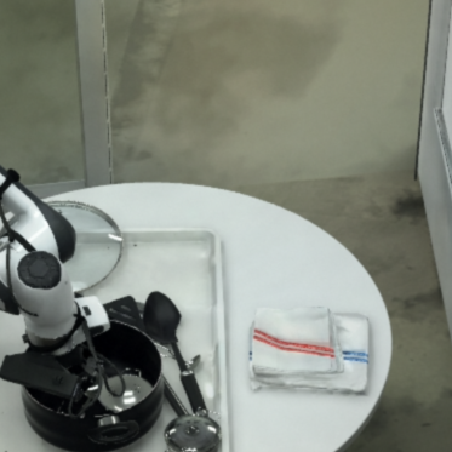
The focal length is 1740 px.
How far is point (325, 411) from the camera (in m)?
3.03
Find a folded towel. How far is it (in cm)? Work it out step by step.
Position in the image: (292, 349)
Endpoints: (253, 341), (339, 341)
Apparent size = 339 - 253 = 86 px
Actual size ≈ 15.8 cm
Distance from the camera = focal length · actual size / apparent size = 1740 · 15.8 / 86 = 319.7 cm
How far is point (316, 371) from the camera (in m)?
3.07
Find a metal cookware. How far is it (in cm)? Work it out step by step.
Position in the image: (200, 427)
Endpoints: (164, 433), (219, 433)
Apparent size = 219 - 164 = 55 px
Actual size ≈ 9.2 cm
Distance from the camera = focal length · actual size / apparent size = 1740 · 9.2 / 55 = 291.1 cm
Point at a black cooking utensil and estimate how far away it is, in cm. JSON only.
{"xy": [160, 325], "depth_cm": 319.9}
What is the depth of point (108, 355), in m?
3.10
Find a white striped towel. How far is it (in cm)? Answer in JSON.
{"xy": [354, 381], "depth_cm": 306.1}
